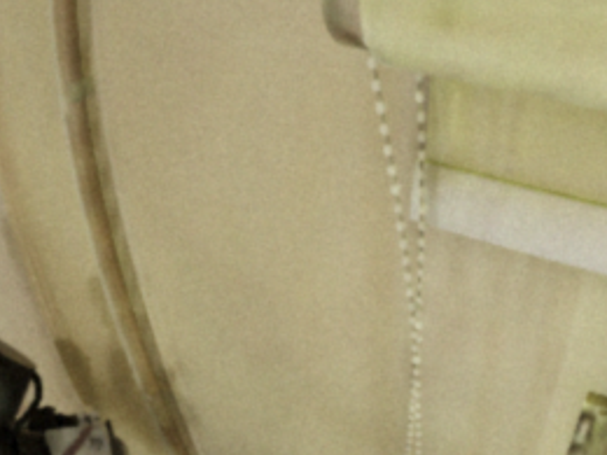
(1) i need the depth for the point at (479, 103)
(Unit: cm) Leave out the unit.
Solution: 18.6
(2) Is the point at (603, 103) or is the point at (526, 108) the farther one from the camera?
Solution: point at (526, 108)
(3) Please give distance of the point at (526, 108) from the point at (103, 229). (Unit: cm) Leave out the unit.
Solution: 37.3
